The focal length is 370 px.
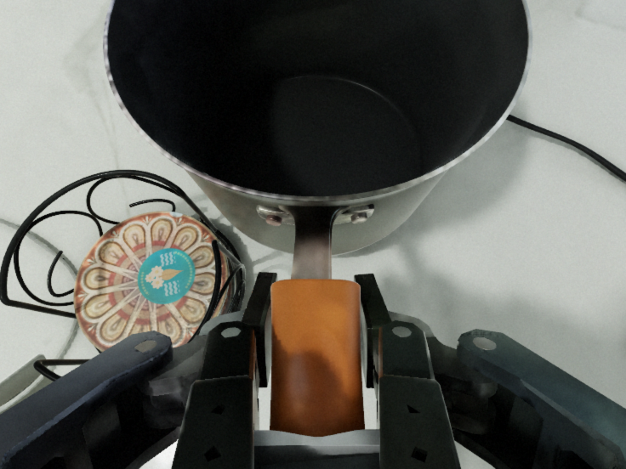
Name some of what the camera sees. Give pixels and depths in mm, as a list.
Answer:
- black wire basket [15, 243]: 202 mm
- black power cable [529, 125]: 293 mm

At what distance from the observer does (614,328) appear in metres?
0.257

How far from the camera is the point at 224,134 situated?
290 millimetres

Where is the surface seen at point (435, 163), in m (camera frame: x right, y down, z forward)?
(0.082, -0.048, 0.244)

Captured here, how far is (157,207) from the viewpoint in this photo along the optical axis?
0.981 ft

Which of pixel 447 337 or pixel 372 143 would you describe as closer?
pixel 447 337

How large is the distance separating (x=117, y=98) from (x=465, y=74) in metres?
0.183

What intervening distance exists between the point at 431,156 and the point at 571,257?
13.4 cm

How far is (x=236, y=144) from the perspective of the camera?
288 mm

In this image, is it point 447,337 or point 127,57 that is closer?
point 127,57

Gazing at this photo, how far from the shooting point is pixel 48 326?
270mm

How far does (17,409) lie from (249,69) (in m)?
0.265

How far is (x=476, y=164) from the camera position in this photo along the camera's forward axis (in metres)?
0.303

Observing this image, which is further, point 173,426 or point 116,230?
point 116,230

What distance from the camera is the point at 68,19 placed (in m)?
0.372

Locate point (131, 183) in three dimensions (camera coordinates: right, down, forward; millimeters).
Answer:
(-151, -42, 307)

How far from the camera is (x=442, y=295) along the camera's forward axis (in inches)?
10.56

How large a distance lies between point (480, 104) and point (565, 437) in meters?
0.159
